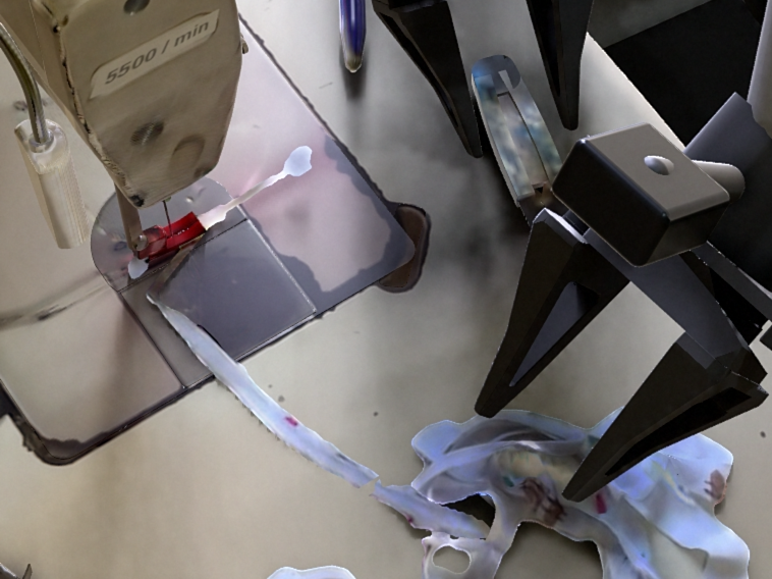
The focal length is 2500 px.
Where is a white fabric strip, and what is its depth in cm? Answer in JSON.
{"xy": [202, 348], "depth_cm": 103.0}
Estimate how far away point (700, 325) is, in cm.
84.5
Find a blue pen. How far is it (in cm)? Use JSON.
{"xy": [350, 16], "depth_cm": 110.6}
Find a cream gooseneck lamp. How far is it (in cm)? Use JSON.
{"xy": [32, 138], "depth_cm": 84.3}
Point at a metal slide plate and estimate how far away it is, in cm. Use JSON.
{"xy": [258, 306], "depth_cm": 104.2}
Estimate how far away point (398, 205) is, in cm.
107.0
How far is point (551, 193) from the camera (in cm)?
106.6
